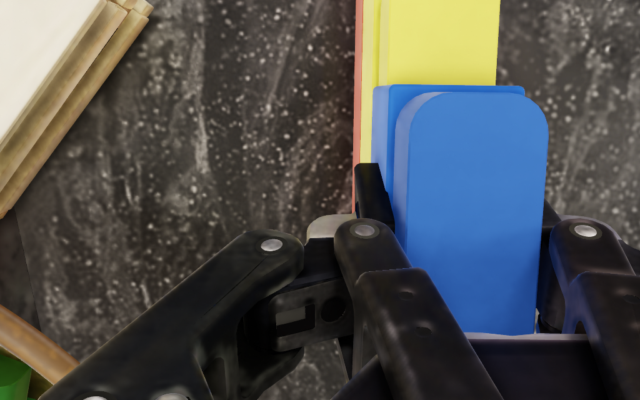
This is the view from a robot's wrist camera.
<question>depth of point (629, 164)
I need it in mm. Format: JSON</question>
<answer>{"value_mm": 268}</answer>
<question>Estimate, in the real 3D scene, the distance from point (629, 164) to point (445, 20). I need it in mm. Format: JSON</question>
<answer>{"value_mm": 152}</answer>
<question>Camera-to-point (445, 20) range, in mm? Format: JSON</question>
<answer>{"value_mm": 158}</answer>
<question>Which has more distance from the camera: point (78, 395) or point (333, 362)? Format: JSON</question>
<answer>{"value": "point (333, 362)"}</answer>
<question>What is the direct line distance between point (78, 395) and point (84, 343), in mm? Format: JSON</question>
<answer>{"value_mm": 212}</answer>
